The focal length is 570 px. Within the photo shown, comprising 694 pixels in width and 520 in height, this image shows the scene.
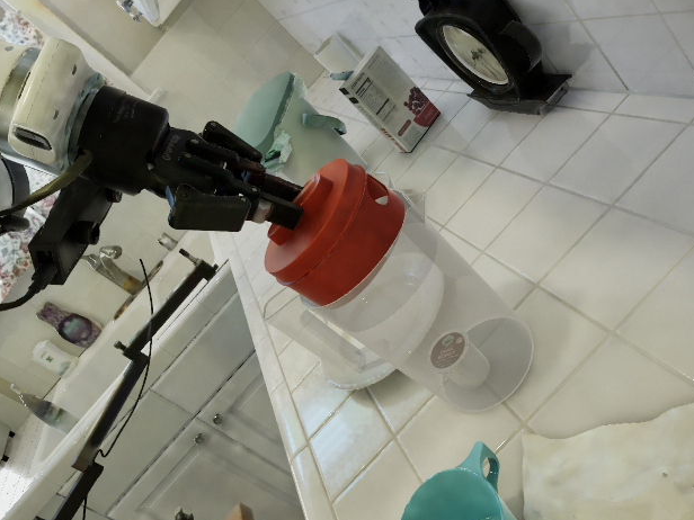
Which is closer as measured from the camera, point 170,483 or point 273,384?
point 273,384

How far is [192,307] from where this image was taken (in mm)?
1430

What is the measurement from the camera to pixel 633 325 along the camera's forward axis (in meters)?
0.498

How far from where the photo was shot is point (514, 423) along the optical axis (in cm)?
52.3

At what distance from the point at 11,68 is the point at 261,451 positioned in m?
1.421

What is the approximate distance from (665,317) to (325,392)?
43.0 cm

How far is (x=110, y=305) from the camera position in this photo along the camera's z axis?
2009 millimetres

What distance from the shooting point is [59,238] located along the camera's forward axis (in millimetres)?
421

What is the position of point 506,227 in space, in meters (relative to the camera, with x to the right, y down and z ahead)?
(0.195, -0.039, 0.705)

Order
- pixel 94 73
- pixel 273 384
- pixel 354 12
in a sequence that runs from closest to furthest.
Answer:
pixel 94 73 → pixel 273 384 → pixel 354 12

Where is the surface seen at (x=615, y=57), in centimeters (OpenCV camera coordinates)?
(30.4, -22.9, 65.6)

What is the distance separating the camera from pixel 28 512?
58.11 inches

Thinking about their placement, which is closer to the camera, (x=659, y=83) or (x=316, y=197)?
(x=316, y=197)

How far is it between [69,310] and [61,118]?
180.9 cm

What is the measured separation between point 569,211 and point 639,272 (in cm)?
13.5

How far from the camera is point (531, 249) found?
0.649 meters

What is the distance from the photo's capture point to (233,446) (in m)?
1.596
